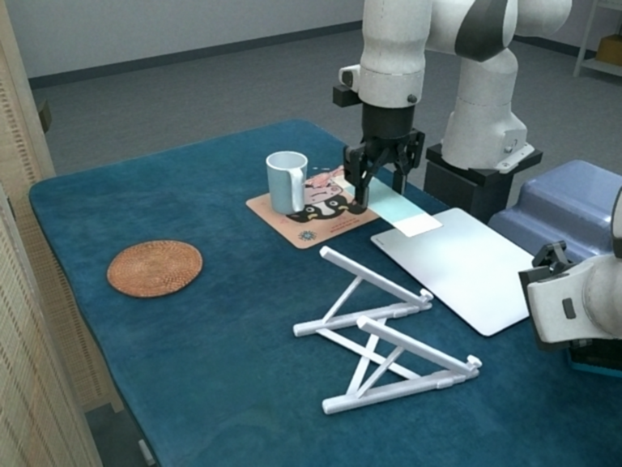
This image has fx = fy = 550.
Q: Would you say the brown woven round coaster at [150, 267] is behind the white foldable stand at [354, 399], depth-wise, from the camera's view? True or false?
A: true
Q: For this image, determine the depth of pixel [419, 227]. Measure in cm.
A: Relative to the camera, pixel [419, 227] sits at a depth of 81.2 cm.
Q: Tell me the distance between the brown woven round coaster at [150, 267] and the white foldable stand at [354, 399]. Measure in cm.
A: As the crow flies, the brown woven round coaster at [150, 267] to the white foldable stand at [354, 399] is 42.3 cm.
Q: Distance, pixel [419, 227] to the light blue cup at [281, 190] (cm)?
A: The Euclidean distance from pixel [419, 227] to the light blue cup at [281, 190] measures 31.8 cm.
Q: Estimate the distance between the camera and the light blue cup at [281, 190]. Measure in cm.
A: From where the picture was taken, the light blue cup at [281, 190] is about 103.5 cm away.
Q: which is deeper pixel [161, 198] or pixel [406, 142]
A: Comparing pixel [406, 142] and pixel [161, 198], the more distant object is pixel [161, 198].
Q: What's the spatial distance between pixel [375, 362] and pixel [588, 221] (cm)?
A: Between pixel [375, 362] and pixel [588, 221], the distance is 56.3 cm.
